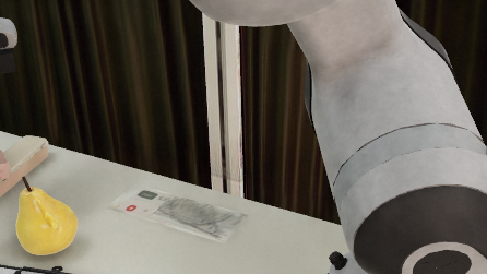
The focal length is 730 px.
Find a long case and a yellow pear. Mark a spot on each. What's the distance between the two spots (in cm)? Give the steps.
Long case: at (24, 171), depth ≈ 111.1 cm
Yellow pear: at (57, 225), depth ≈ 90.5 cm
Difference in the image plane ≈ 11.4 cm
Depth difference = 111.1 - 90.5 = 20.6 cm
Straight-line distance = √(difference in the image plane² + depth difference²) = √(11.4² + 20.6²) = 23.5 cm
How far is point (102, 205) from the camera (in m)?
1.030
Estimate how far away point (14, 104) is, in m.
1.328
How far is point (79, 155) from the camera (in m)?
1.166
